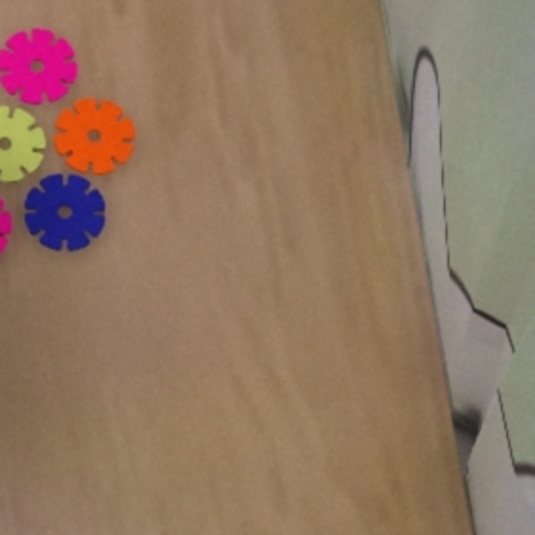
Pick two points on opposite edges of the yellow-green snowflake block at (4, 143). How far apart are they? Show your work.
True size ≈ 3.2 cm
Endpoints: (4, 106), (4, 182)
Apparent size = 182 − 106 = 76 px
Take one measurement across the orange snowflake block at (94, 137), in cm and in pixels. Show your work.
True size ≈ 3.3 cm
Endpoints: (53, 137), (134, 137)
Apparent size = 134 − 53 = 81 px
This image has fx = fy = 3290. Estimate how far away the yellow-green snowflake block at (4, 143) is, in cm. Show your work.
Depth = focal length × true size / apparent size = 3290 × 3.2 / 76 = 138.5 cm
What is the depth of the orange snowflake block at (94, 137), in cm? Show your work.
Depth = focal length × true size / apparent size = 3290 × 3.3 / 81 = 134.0 cm
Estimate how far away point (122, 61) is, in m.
1.347
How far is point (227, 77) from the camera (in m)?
1.347
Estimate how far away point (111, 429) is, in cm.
129.7
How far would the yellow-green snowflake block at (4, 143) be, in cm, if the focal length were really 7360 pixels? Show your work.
Depth = focal length × true size / apparent size = 7360 × 3.2 / 76 = 309.9 cm
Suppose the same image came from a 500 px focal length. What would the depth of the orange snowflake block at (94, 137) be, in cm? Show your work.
Depth = focal length × true size / apparent size = 500 × 3.3 / 81 = 20.4 cm
